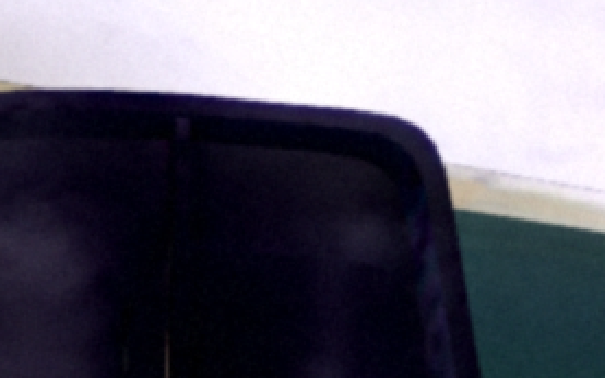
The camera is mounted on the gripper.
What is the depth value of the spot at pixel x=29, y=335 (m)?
0.129 m

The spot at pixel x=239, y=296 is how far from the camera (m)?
0.130 m

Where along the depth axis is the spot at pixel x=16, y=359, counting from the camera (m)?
0.128 m

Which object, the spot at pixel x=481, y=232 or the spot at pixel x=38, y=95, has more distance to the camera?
the spot at pixel x=481, y=232

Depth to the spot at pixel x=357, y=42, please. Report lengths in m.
0.365 m

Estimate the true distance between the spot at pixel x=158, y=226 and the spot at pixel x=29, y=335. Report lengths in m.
0.017 m

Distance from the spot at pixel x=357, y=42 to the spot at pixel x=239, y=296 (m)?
0.241 m

